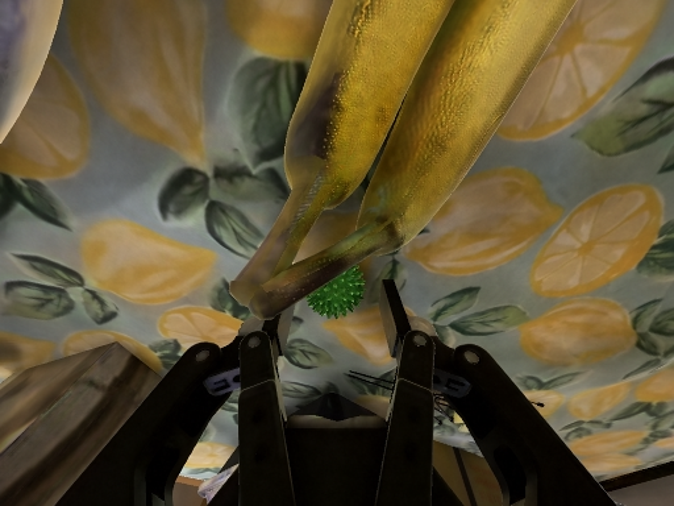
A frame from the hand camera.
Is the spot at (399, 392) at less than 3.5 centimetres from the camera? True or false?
false
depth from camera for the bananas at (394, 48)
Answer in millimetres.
Depth: 69 millimetres.
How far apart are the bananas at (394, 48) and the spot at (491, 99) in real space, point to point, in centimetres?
It comes to 3.7 centimetres.
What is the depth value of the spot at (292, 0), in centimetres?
The depth is 8.2 centimetres.
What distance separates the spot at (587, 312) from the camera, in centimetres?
16.8 centimetres.
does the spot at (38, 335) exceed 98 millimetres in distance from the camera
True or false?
true
